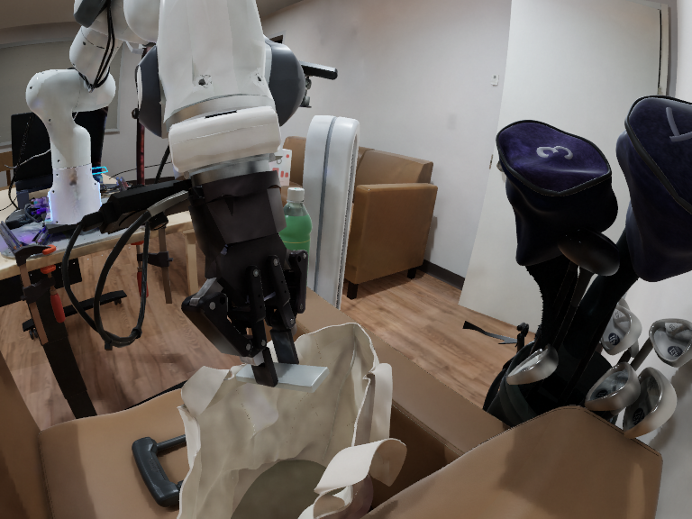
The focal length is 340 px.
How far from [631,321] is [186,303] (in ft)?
1.370

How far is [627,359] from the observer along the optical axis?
1.046 feet

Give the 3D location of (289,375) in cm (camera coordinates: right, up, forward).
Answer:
(-4.9, -10.0, 28.4)

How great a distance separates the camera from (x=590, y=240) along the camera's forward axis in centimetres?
21.2

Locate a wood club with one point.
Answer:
(599, 250)

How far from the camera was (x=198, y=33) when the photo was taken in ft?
0.612

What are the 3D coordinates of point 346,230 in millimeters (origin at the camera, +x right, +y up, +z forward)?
(1, 91, 1063)

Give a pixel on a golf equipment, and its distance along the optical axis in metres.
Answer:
(574, 377), 0.333 metres

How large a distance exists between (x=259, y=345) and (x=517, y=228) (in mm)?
247

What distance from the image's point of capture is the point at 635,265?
208 millimetres

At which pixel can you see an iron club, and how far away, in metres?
[674, 332], 0.236 metres

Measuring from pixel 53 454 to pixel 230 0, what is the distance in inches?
30.09

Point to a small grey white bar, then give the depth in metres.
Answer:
(314, 374), 0.277 metres

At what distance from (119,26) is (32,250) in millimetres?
504

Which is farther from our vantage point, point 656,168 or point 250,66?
point 250,66

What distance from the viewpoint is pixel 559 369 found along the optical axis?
1.503ft

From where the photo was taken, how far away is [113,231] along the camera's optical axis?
243mm

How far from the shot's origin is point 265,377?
275 millimetres

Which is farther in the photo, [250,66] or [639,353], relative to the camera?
[639,353]

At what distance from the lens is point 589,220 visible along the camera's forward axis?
213mm

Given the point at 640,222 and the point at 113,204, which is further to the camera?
the point at 113,204
